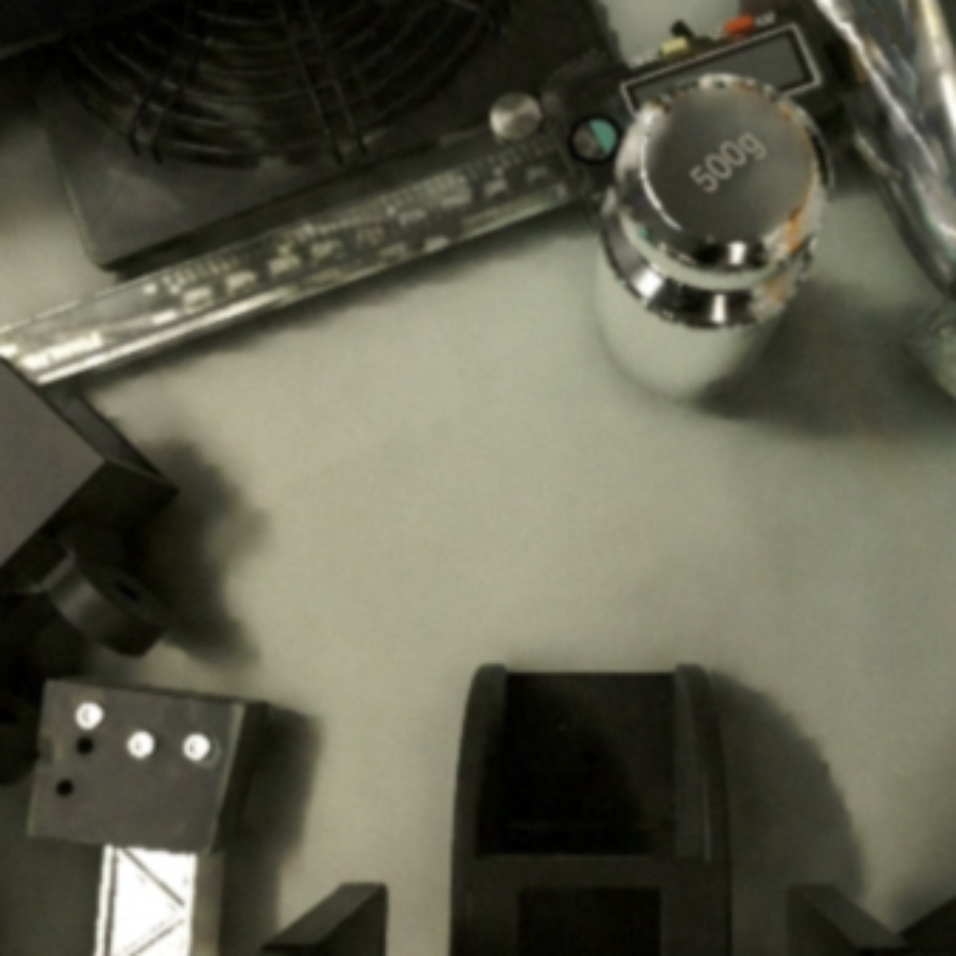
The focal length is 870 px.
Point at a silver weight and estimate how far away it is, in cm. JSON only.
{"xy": [744, 177], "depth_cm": 13.4}
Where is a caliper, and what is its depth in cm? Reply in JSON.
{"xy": [812, 75], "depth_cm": 18.4}
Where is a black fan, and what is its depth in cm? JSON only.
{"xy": [384, 46], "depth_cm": 20.0}
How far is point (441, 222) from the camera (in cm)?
18.9
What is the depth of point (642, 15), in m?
0.21
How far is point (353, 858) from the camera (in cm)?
18.1
